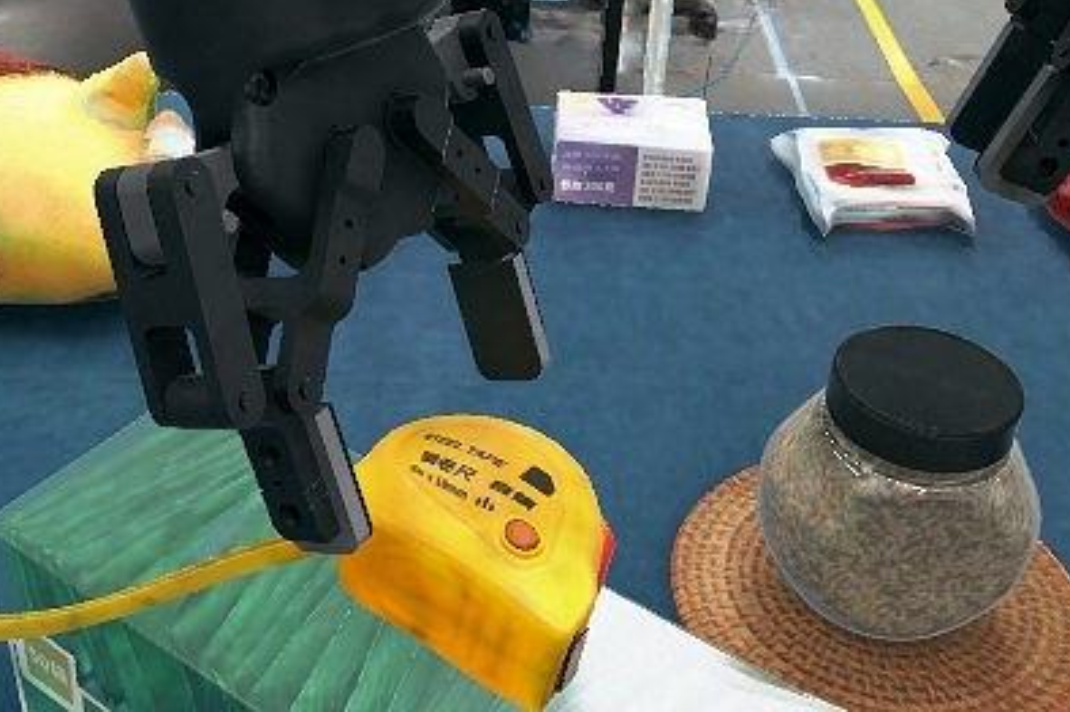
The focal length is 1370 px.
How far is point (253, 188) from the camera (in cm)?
30.6
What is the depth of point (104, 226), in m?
0.29
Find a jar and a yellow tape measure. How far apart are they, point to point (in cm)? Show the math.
Jar: at (821, 501), depth ≈ 46.9 cm
Yellow tape measure: at (482, 544), depth ≈ 34.7 cm
Offset in the image plane ≈ 11.5 cm
Depth offset = 46.9 − 34.7 = 12.2 cm
Straight-line distance = √(offset in the image plane² + depth offset²) = √(11.5² + 12.2²) = 16.8 cm
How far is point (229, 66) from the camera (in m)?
0.30
